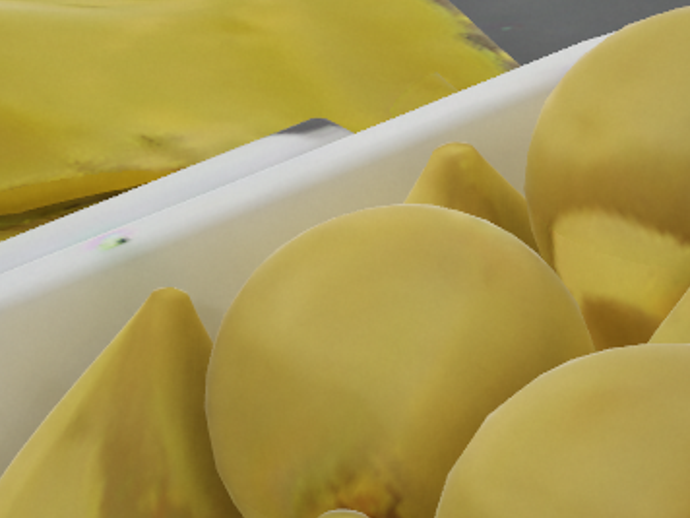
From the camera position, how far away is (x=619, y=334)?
20.12 inches

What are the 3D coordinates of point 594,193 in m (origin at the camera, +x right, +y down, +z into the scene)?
(0.036, -0.010, 0.502)

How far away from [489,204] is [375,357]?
6.7 centimetres

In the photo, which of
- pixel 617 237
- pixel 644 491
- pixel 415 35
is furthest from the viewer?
pixel 415 35

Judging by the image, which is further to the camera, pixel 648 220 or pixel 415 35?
pixel 415 35

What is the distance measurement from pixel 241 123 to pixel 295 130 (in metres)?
0.105

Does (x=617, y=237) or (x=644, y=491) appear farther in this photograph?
(x=617, y=237)

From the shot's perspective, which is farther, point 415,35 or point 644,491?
point 415,35

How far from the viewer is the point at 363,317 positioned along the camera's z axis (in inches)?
18.55

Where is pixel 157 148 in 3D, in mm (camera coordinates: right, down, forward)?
(-37, -22, 678)

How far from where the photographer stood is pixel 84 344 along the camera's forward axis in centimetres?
54.8

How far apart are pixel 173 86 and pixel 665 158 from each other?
8.57 inches

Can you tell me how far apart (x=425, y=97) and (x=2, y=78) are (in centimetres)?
8.6

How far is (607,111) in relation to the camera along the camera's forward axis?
19.87 inches

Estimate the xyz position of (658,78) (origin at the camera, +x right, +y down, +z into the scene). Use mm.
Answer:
(46, -26, 504)

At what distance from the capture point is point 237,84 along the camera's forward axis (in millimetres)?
702

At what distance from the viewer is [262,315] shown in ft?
1.575

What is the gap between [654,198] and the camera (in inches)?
19.53

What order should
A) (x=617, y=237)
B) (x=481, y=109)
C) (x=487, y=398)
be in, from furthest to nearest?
1. (x=481, y=109)
2. (x=617, y=237)
3. (x=487, y=398)

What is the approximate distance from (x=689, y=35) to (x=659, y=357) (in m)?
0.085

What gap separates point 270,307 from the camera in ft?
1.574

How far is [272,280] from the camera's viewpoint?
19.05 inches

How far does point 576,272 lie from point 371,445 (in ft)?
0.187
